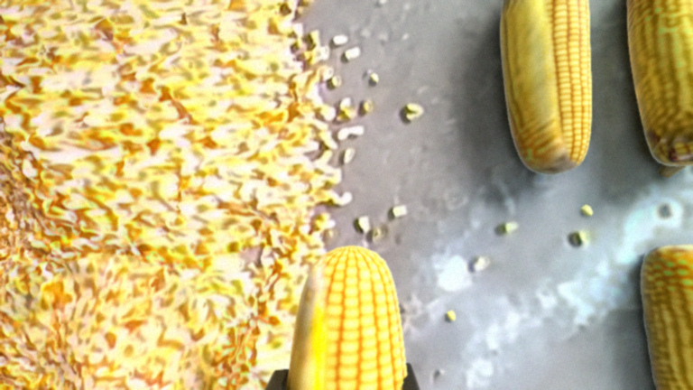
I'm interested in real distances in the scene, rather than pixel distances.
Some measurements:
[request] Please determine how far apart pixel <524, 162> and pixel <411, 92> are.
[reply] 11.6 centimeters or so.
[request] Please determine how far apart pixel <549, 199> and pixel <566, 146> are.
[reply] 6.0 centimeters or so.
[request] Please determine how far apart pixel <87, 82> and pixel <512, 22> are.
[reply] 35.9 centimeters or so.
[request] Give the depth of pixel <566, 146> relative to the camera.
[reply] Maybe 23.4 centimeters.
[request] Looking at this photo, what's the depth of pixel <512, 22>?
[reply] Its depth is about 24.9 centimeters.
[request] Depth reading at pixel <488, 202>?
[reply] It's roughly 28.6 centimeters from the lens.
